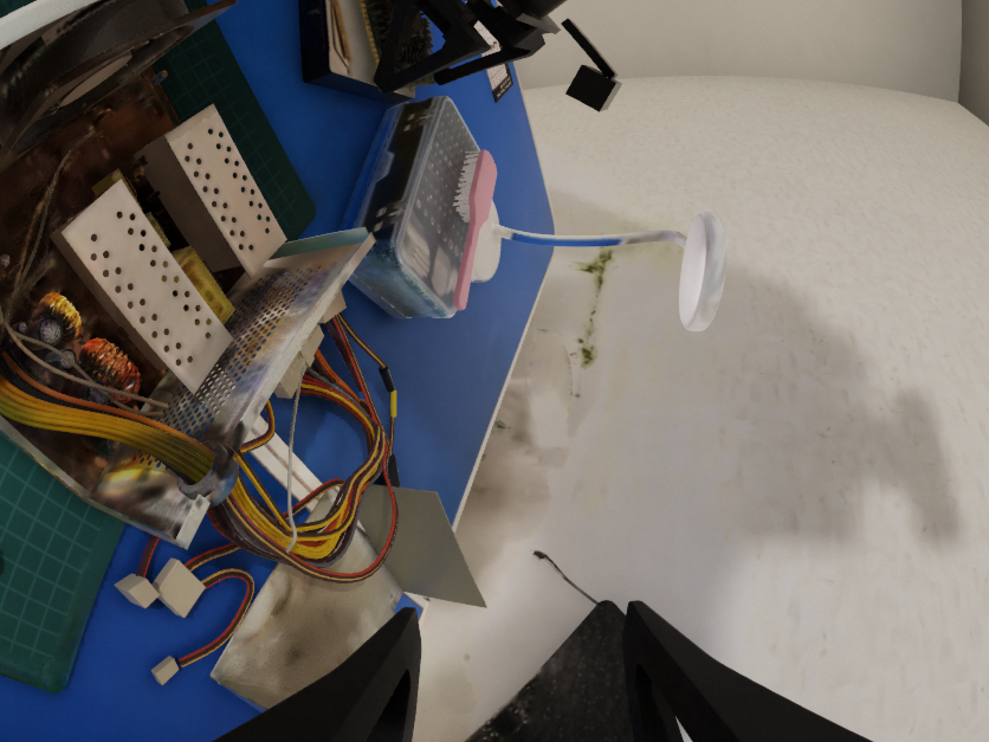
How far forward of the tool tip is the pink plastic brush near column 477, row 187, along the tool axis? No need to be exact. approximately 29 centimetres
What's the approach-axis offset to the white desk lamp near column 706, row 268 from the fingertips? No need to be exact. approximately 28 centimetres
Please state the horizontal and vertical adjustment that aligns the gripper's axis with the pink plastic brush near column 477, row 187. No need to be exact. left by 3 centimetres and up by 12 centimetres
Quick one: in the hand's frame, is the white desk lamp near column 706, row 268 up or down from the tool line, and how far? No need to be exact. up by 7 centimetres
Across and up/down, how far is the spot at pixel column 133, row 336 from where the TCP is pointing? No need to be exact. left by 15 centimetres and up by 6 centimetres
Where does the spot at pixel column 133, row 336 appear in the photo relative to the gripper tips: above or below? above
